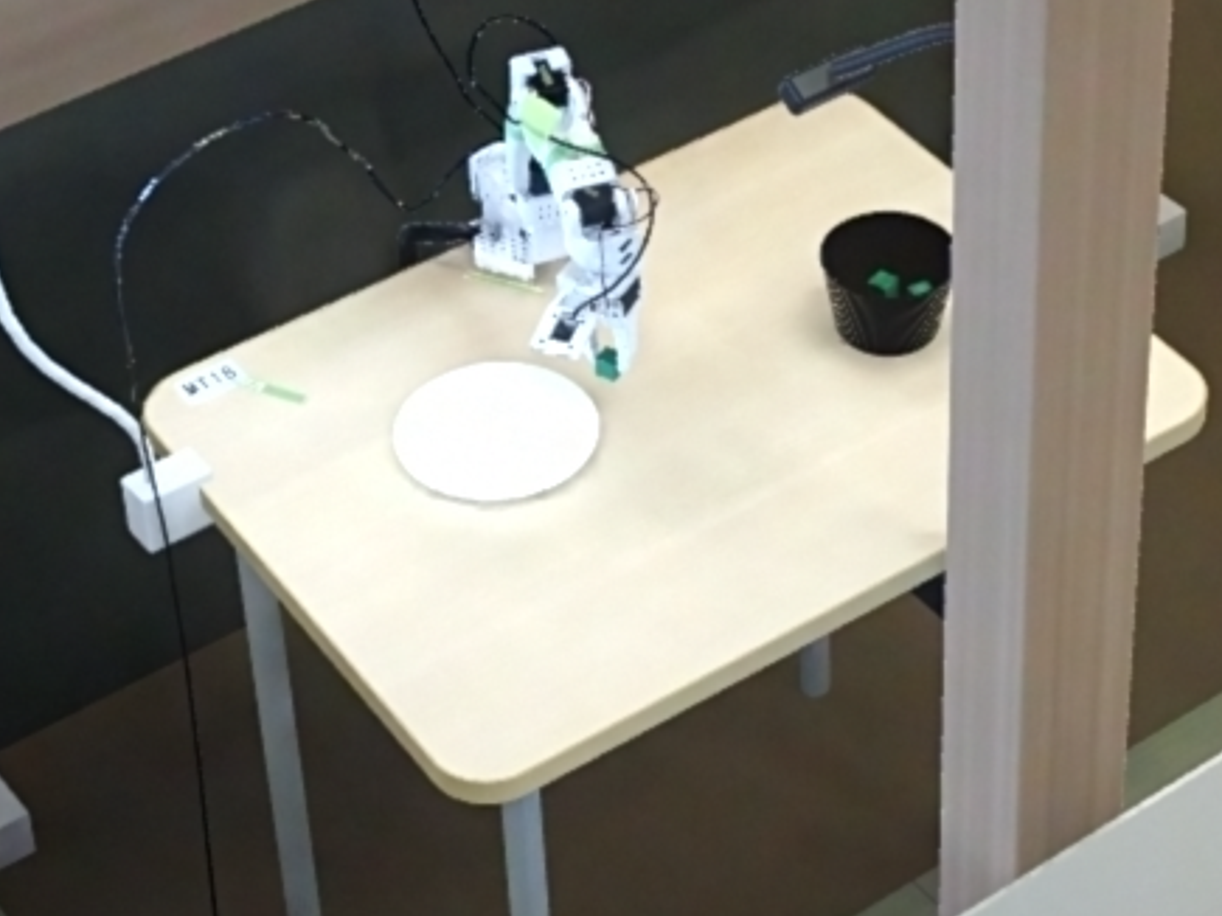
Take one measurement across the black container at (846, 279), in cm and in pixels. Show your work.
Actual size ≈ 13.9 cm
Edge pixels: (884, 211), (884, 356)
Size in the image = 356 - 211 = 145 px
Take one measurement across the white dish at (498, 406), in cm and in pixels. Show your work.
Actual size ≈ 17.7 cm
Edge pixels: (396, 431), (597, 431)
Size in the image = 597 - 396 = 201 px
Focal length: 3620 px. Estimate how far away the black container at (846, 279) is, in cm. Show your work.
Distance = focal length · actual size / size in the image = 3620 · 13.9 / 145 = 347.0 cm
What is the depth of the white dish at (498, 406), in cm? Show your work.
Distance = focal length · actual size / size in the image = 3620 · 17.7 / 201 = 318.8 cm
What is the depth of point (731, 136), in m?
3.533
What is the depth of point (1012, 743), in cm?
209.8
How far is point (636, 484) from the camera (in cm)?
313.1
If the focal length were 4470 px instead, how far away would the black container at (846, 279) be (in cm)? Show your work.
Distance = focal length · actual size / size in the image = 4470 · 13.9 / 145 = 428.5 cm
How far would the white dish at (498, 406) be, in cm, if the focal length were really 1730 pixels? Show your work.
Distance = focal length · actual size / size in the image = 1730 · 17.7 / 201 = 152.3 cm
